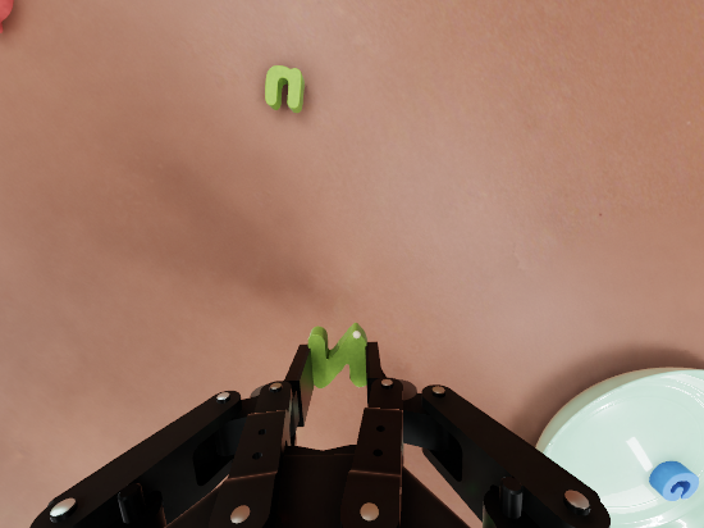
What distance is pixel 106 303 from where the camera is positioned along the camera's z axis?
0.24 m

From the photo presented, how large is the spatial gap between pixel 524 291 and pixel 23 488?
0.48 m

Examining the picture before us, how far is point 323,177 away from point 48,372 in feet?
0.92

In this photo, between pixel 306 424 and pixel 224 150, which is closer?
pixel 224 150

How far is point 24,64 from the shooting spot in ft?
0.67

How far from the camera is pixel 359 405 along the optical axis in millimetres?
258

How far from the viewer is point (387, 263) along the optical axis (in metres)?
0.23

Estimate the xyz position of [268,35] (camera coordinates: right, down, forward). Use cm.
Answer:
(-5.3, -14.4, 20.0)

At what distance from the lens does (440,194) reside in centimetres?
22.0

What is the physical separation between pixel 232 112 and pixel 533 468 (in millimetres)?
238

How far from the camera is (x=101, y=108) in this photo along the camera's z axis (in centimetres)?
20.9

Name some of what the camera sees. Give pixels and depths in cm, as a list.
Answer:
- blue round letter (677, 485): 25.5 cm

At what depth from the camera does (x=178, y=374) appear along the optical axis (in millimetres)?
253

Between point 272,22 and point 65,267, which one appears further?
point 65,267

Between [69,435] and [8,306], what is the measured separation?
122mm

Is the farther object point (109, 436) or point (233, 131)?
point (109, 436)

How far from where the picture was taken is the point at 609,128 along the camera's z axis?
0.691 ft

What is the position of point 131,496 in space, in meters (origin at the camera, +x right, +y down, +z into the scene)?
(-0.055, 0.058, 0.075)
